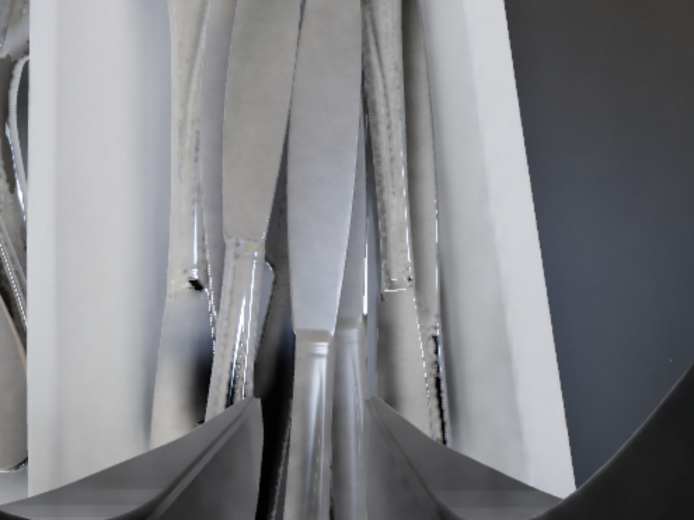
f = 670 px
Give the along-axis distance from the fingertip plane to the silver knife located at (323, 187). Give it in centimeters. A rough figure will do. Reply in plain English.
For the fingertips to be even with the silver knife located at (323, 187), the arm must advance 6 centimeters.

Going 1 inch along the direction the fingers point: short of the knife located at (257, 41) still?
yes

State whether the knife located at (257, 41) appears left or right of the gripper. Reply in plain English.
With the gripper as reference, the knife located at (257, 41) sits to the left.

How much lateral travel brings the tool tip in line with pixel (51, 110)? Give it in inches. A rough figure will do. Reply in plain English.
The sideways correction needed to align the end effector with pixel (51, 110) is 2 inches left.

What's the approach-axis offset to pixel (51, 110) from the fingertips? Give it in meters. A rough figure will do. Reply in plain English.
The remaining forward travel before the fingers are even with pixel (51, 110) is 0.04 meters.

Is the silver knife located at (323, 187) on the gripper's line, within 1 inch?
yes

